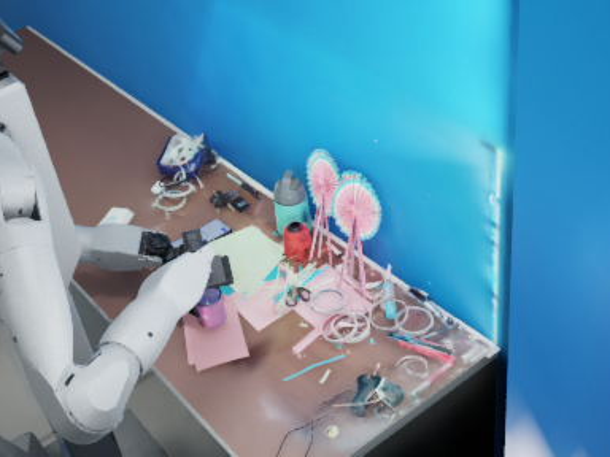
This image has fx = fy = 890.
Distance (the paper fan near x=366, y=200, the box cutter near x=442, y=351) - 0.39 m.
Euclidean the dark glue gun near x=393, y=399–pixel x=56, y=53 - 2.23 m.
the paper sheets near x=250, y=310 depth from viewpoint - 2.19 m.
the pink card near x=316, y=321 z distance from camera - 2.13 m.
